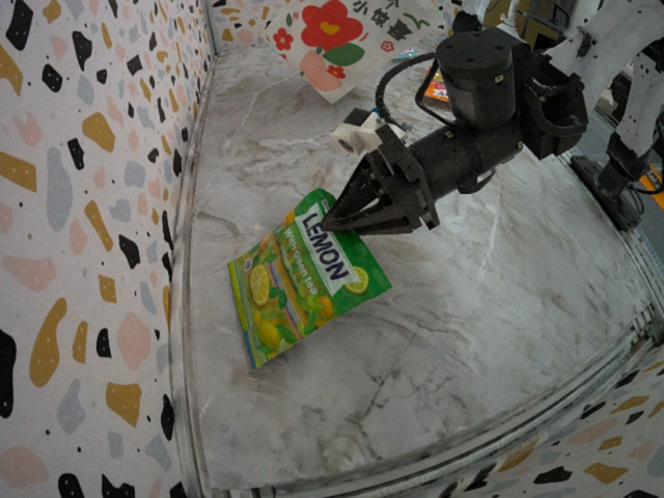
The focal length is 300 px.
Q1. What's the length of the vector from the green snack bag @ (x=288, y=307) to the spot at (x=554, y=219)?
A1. 43.0 cm

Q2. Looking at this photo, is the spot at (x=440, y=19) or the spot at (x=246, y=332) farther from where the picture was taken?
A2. the spot at (x=440, y=19)

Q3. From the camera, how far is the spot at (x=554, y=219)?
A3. 38.5 cm

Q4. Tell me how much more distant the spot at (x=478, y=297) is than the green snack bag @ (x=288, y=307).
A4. 5.5 cm

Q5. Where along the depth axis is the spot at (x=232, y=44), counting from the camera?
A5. 83.2 cm

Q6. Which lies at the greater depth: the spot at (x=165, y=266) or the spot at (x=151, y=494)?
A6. the spot at (x=165, y=266)

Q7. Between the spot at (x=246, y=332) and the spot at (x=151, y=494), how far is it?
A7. 18.9 cm

